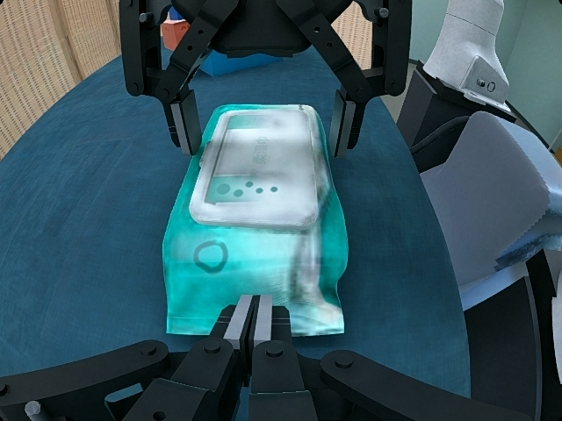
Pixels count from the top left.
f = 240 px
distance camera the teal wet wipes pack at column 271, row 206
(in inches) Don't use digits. Five inches
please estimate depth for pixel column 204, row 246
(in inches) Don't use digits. Four inches
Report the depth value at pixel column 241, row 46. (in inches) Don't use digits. Four inches
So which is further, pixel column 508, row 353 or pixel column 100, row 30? Pixel column 100, row 30
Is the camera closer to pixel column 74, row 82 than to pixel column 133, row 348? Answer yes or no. No
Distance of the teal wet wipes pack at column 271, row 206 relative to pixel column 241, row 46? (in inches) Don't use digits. Three inches
